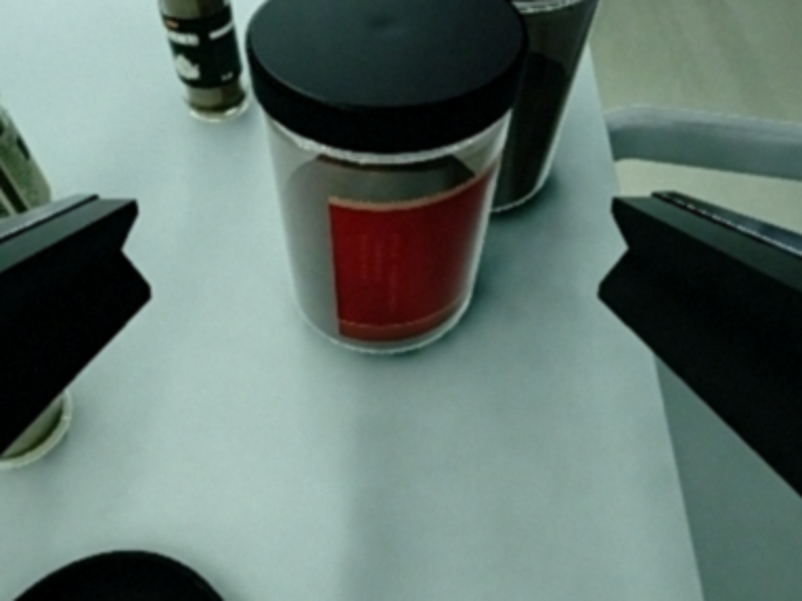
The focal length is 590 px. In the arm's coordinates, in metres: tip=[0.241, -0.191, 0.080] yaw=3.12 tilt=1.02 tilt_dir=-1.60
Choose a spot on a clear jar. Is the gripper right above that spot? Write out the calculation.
Clear jar: at (386, 229)
Where the gripper would land: (372, 448)
Offset right in the image ~ 0.004 m
Offset up in the image ~ 0.041 m
Image right, in the arm's axes = (cos(yaw), sin(yaw)) = (cos(3.12), sin(3.12)) = (-1.000, 0.022)
Image up, in the arm's axes = (-sin(yaw), cos(yaw)) = (-0.022, -1.000)
Move = offset right * image right + offset up * image up = 0.004 * (-1.000, 0.022) + 0.041 * (-0.022, -1.000) = (-0.005, -0.041) m
New position = tip + move = (0.241, -0.191) + (-0.005, -0.041) = (0.236, -0.232) m
Distance to move = sqrt((-0.005)**2 + (-0.041)**2) = 0.041 m
Lined up (within 0.02 m)? 0.041 >= 0.02, so no
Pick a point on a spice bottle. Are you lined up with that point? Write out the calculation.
Spice bottle: at (216, 99)
Where the gripper would land: (372, 448)
Offset right in the image ~ -0.086 m
Offset up in the image ~ 0.204 m
Image right, in the arm's axes = (cos(yaw), sin(yaw)) = (cos(3.12), sin(3.12)) = (-1.000, 0.022)
Image up, in the arm's axes = (-sin(yaw), cos(yaw)) = (-0.022, -1.000)
Move = offset right * image right + offset up * image up = -0.086 * (-1.000, 0.022) + 0.204 * (-0.022, -1.000) = (0.082, -0.206) m
New position = tip + move = (0.241, -0.191) + (0.082, -0.206) = (0.323, -0.397) m
Distance to move = sqrt(0.082**2 + (-0.206)**2) = 0.222 m
Lined up (within 0.02 m)? 0.222 >= 0.02, so no
